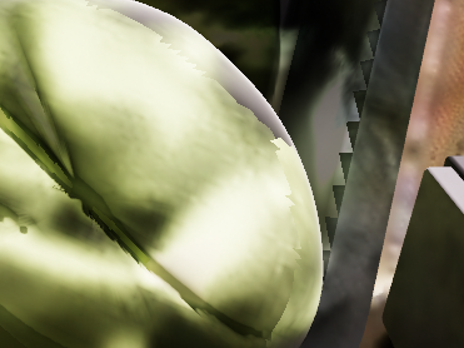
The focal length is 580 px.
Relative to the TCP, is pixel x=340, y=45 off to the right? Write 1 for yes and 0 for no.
1

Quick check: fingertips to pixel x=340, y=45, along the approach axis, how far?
7.2cm

